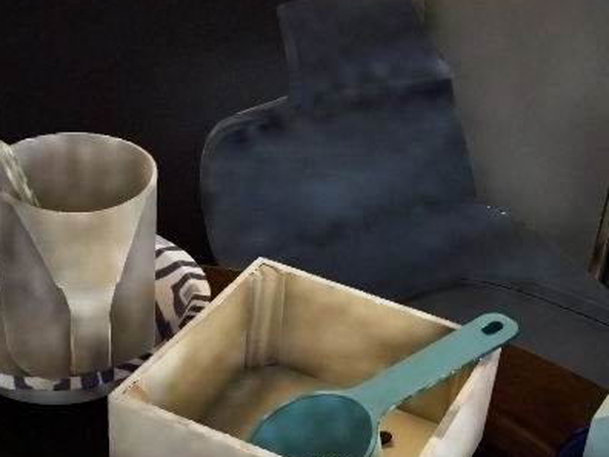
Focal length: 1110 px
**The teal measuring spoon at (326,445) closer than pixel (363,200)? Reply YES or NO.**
YES

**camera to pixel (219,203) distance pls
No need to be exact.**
About 1.7 m

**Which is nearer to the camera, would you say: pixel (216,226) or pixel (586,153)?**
Pixel (216,226)

